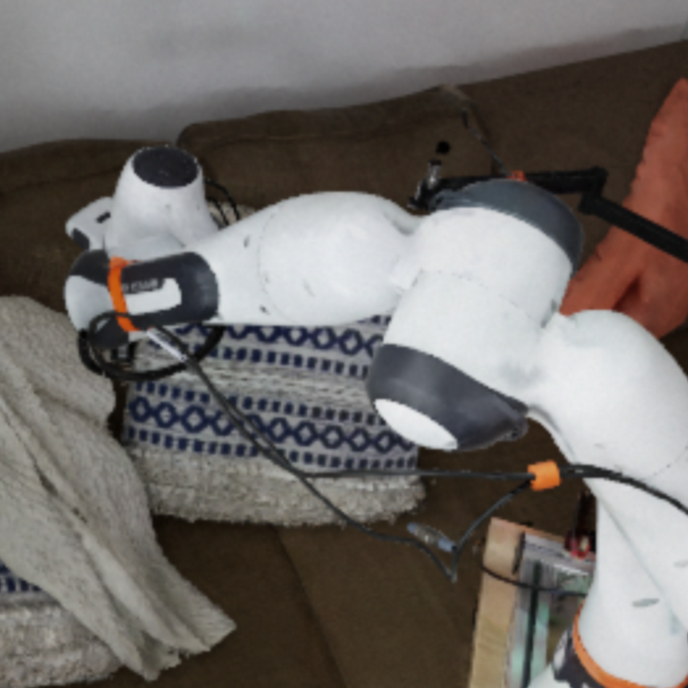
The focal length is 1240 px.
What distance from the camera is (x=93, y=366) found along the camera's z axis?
121.8 cm

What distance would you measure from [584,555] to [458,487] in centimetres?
46.7

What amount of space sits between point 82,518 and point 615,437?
0.849 metres

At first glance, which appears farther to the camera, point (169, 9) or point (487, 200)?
point (169, 9)

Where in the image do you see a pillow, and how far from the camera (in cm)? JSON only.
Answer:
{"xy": [1, 623], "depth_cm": 145.5}

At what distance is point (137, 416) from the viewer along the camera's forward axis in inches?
70.90

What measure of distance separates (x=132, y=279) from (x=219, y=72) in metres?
1.047

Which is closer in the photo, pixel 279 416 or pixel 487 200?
pixel 487 200

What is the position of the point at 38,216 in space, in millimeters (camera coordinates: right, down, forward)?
(-442, -183, 1755)

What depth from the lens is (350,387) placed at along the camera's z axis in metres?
1.837

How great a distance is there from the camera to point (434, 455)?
6.719ft

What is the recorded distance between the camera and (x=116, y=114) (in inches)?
79.89

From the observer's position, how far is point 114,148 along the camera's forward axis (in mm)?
1858

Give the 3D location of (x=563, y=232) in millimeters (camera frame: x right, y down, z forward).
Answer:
(162, -84, 942)

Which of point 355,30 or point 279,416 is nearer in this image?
point 279,416

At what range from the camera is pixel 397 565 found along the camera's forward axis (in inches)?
73.33

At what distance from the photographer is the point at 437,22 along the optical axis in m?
2.229

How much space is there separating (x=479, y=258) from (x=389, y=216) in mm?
76
